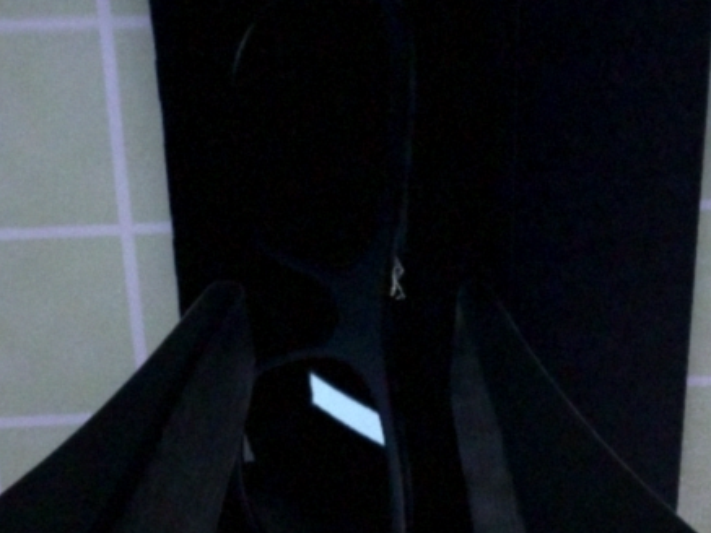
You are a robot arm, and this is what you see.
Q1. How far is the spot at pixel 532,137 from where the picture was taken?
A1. 0.116 m.

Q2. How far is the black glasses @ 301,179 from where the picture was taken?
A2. 0.128 m.

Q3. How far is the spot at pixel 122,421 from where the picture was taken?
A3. 0.082 m.

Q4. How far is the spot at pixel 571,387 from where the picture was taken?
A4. 0.137 m.

